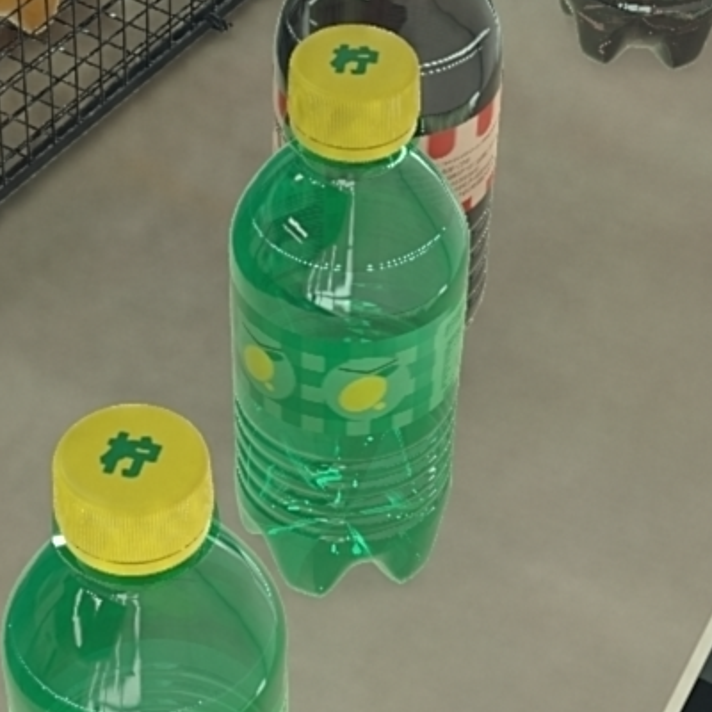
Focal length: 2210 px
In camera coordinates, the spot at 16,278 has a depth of 67.8 cm.
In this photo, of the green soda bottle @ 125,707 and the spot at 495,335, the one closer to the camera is the green soda bottle @ 125,707.
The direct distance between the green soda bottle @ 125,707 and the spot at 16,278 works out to 27.9 cm.
